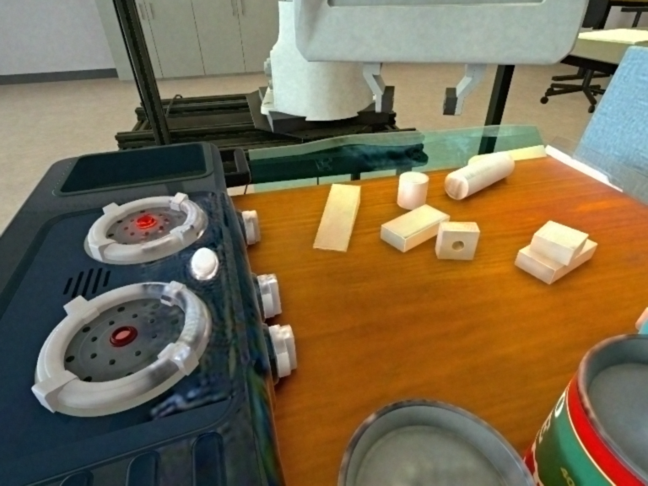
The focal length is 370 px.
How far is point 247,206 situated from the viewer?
0.398m

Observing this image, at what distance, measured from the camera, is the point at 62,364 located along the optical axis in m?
0.180

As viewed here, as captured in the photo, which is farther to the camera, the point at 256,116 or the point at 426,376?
the point at 256,116

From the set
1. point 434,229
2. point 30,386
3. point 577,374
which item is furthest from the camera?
point 434,229

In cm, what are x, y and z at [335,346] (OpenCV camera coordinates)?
(0.7, 6.7, 24.3)

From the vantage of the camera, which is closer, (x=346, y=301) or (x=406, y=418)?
(x=406, y=418)

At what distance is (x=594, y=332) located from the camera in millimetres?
249

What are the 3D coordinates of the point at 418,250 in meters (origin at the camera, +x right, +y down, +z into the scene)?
(0.082, 0.006, 0.328)

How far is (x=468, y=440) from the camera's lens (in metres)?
0.144

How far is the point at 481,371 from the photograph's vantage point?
0.225m

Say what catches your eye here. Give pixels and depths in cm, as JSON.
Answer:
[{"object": "wooden rectangular block", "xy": [405, 229], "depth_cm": 32.9}, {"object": "small wooden block", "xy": [463, 240], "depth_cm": 30.3}, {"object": "long wooden cylinder", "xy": [477, 178], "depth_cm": 38.9}, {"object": "short wooden cylinder", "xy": [407, 197], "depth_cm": 37.8}, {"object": "wooden wedge", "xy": [345, 209], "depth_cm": 36.4}]

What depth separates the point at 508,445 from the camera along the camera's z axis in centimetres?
13.3

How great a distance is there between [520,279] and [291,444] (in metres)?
0.211

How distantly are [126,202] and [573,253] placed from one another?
359 millimetres

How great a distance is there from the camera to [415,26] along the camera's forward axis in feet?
0.875

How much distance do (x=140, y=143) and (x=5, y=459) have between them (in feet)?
1.748

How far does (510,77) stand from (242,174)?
1.262 m

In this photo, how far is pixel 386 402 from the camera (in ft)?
0.691
